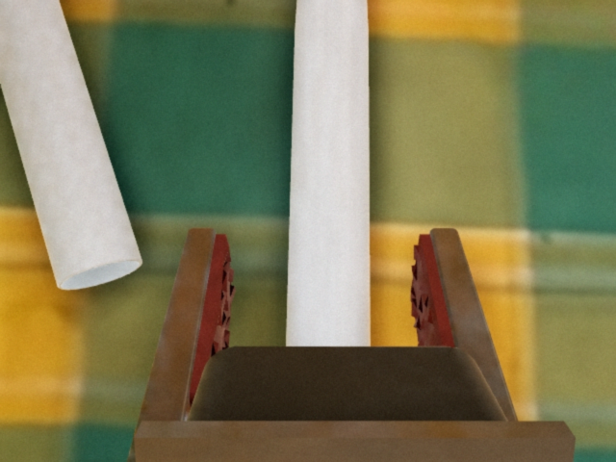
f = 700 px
Should you shift left or right to be lined up with the point at <95, 133>?
A) right B) left
B

How far is the point at <330, 170> beyond where the jaws currently end, along the gripper axis, in centimetres?
1.5cm

Which way is the point at <284, 134> from the fingertips, left or right, and how far, in centimetres?
Left: 0.8cm

For the point at <330, 170>, what's the left/right correction for the gripper, in centimetres?
Right: 0.2cm

